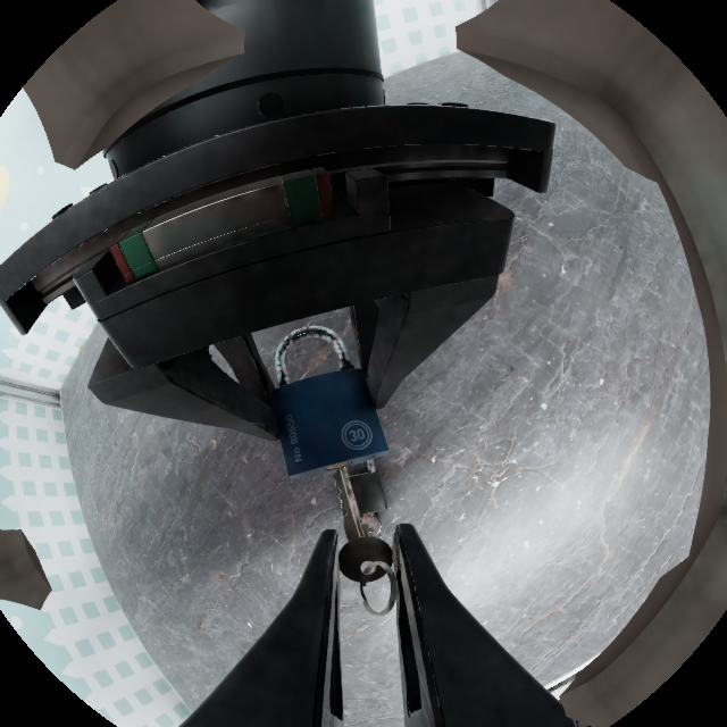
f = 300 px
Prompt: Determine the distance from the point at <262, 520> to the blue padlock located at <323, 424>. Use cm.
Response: They're about 18.1 cm apart.

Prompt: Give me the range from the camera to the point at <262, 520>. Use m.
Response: It's roughly 0.225 m from the lens.

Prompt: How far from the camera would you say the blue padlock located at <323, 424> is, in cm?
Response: About 10.3 cm.

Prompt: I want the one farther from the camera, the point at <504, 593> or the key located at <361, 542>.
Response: The more distant is the point at <504, 593>.

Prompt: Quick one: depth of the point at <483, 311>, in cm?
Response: Roughly 21.4 cm from the viewpoint.

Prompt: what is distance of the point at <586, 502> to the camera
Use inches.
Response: Estimated at 6.3 in.

